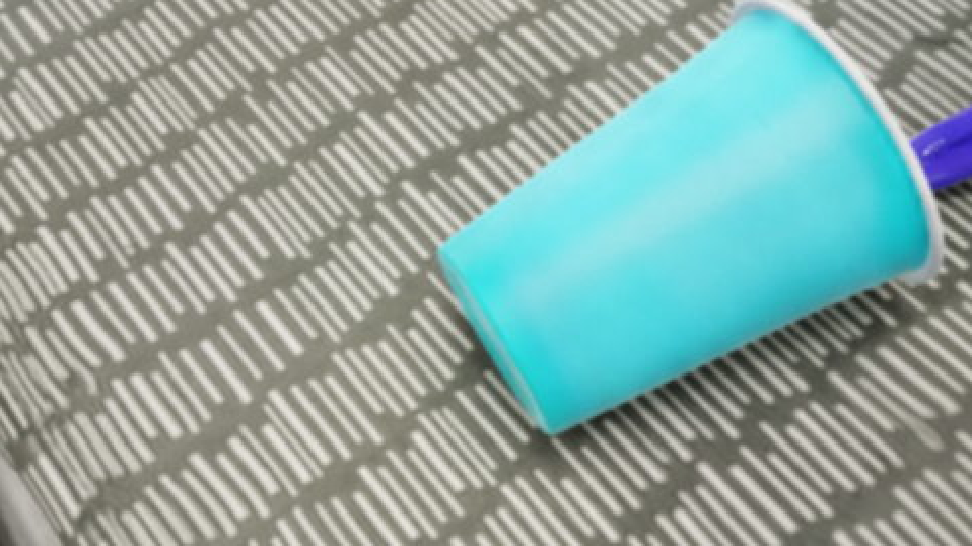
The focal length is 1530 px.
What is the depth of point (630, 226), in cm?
40.6
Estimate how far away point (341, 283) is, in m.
0.487
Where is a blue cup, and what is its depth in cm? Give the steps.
Pixel: (741, 222)
Opposite edges: (483, 341), (888, 109)
Size in pixels = √((888 − 483)² + (341 − 109)²) = 467 px
True size ≈ 12.4 cm
Distance from the camera = focal length × true size ÷ size in pixels = 1530 × 12.4 ÷ 467 = 40.6 cm
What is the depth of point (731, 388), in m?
0.451
